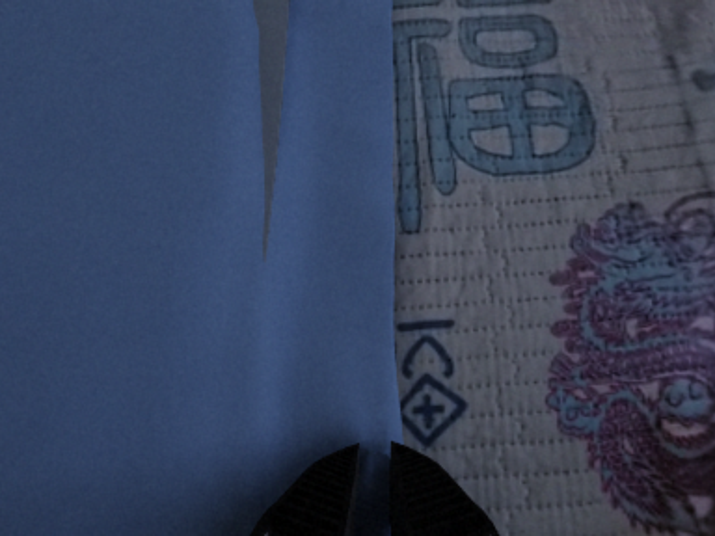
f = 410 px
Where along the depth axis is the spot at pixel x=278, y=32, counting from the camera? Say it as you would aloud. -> eight inches
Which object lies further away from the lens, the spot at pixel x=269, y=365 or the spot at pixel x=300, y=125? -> the spot at pixel x=300, y=125
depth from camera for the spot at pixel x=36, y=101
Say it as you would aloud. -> eight inches
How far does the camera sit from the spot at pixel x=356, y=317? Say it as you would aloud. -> seven inches
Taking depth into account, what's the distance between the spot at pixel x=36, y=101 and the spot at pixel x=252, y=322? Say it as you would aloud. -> six inches
